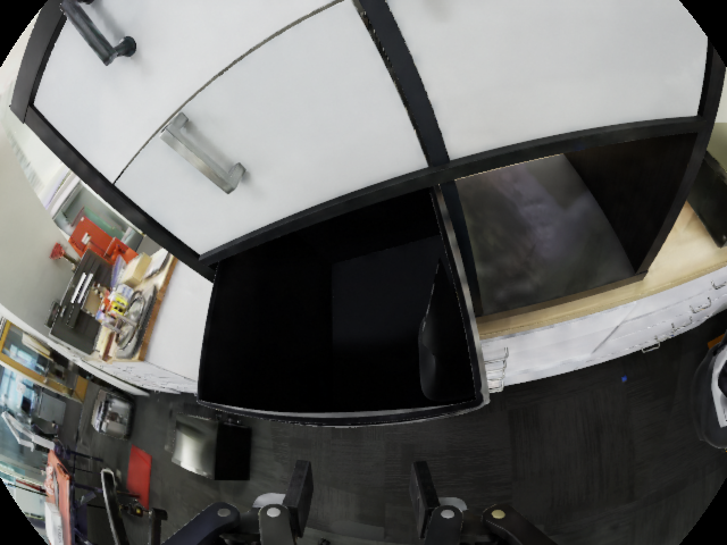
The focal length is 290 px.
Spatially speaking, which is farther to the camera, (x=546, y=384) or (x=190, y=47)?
(x=546, y=384)

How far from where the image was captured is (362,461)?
1.243 meters

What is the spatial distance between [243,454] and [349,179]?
73.67 inches

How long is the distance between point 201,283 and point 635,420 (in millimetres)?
2503

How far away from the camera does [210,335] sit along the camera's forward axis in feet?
1.114

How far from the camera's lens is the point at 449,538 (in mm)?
63

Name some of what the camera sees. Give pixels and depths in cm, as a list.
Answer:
- counter drawer (584, 328): 52.1 cm
- small appliance (220, 438): 135.7 cm

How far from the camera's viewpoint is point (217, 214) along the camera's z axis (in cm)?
30.3

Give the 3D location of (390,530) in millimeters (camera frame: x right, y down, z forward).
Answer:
(128, 1238, 980)

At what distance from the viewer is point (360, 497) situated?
1.133m

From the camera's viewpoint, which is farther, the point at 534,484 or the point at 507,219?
the point at 534,484

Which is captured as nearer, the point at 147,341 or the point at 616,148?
the point at 616,148

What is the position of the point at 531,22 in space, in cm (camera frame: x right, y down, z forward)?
(12.1, -18.1, 12.5)

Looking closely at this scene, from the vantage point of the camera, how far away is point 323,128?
219 mm

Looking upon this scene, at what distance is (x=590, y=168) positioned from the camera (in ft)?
1.567

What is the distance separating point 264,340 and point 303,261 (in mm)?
218

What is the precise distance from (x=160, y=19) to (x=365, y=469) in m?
1.623

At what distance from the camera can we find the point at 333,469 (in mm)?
1273
